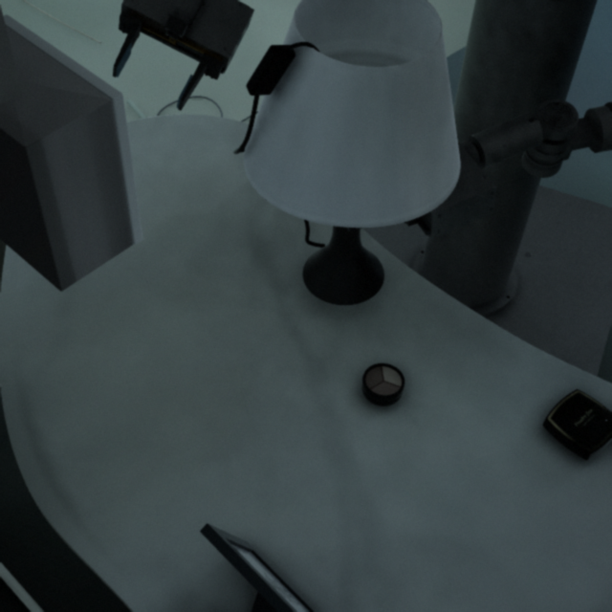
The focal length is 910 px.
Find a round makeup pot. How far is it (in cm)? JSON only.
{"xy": [388, 378], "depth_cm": 106.0}
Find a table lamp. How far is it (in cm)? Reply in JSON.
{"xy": [330, 129], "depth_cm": 85.9}
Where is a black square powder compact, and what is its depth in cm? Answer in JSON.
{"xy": [576, 421], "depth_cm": 102.7}
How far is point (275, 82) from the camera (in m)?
0.88
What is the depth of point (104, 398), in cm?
104.9
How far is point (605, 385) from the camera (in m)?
1.09
